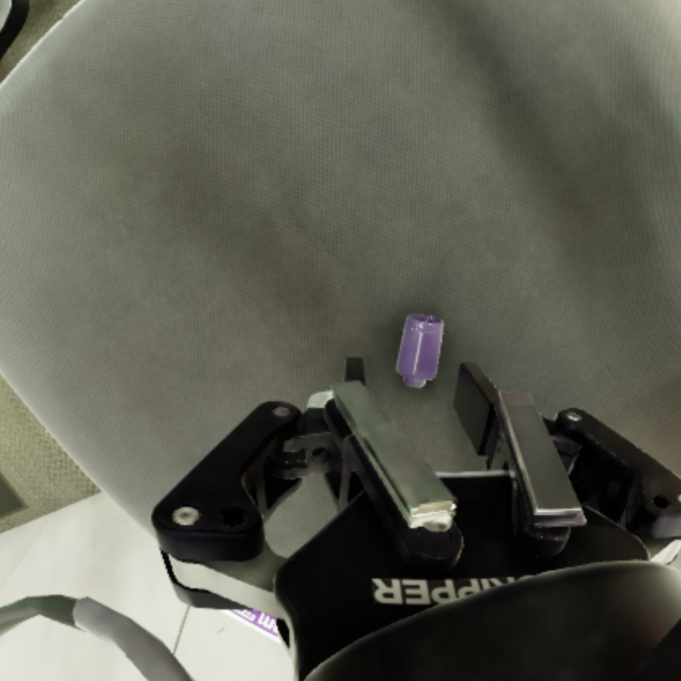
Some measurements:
- Please identify which of the point at (585, 117) and the point at (99, 579) is nearest the camera. Answer in a sentence.
- The point at (585, 117) is in front.
- What distance separates the purple cylinder at (420, 333) from the camera? In mm, please. Tell me briefly.
- Somewhere near 173 mm.
- Depth estimate for the point at (220, 64), please. In mm, please. Tell me briefly.
- Around 143 mm.
- Under 30 mm from the camera, the point at (238, 589)? Return a boolean.
- false
- Give me the depth of the point at (285, 348). In mm, please. Answer in a sentence.
- I'd estimate 191 mm.
- Is it the point at (127, 538) or the point at (514, 20) that's closer to the camera? Tell me briefly.
- Should be the point at (514, 20).
